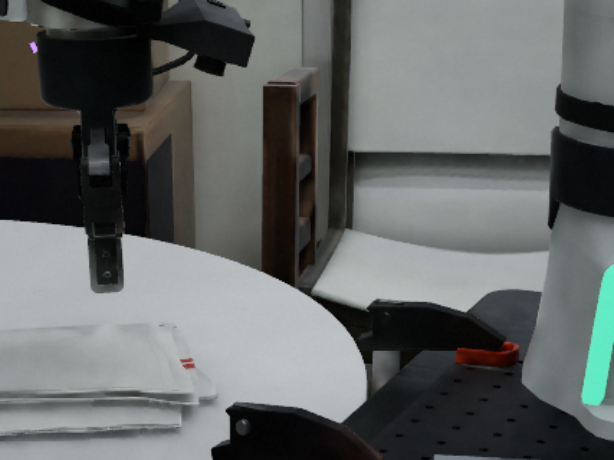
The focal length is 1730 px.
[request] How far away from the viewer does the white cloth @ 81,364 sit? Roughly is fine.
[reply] Approx. 125 centimetres.
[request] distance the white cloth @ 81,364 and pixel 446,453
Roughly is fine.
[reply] Approx. 37 centimetres.
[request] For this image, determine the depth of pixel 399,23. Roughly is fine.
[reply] Approx. 225 centimetres.
